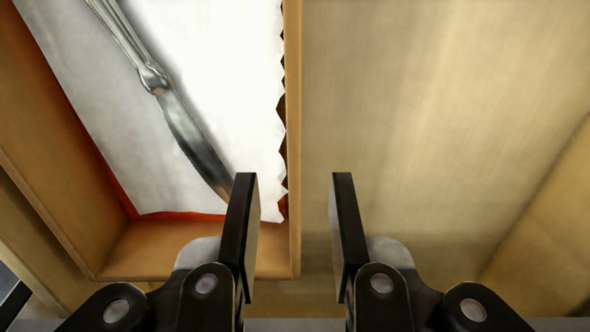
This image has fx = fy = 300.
Prompt: What is the remaining forward travel for the fingers to reach the knife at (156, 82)? In centimetres, please.
Response: Roughly 7.9 cm ahead of the tips.

Prompt: Is the gripper going to be short of the point at (198, 92) even after moving 20 cm in the direction it points? Yes or no?
Response: No

Prompt: Which way, and how far, should the hand shift sideways to be centered on the knife? In centimetres, please.
Response: Looks like 7.7 cm to the left.

Prompt: What is the remaining forward travel for the fingers to reach the point at (215, 230)? In centimetres, please.
Response: Roughly 7.6 cm.

Prompt: Robot self-check: advance 4 cm in gripper direction; still short of the point at (580, 219)? Yes or no?
Response: Yes

Prompt: For the point at (215, 230), what's the left/right correction for the gripper? In centimetres, please.
Response: My estimate is 6.4 cm to the left.

Prompt: Lateral shift needed to align the end effector with the point at (580, 219)? In centimetres, please.
Response: Approximately 19.7 cm to the right.

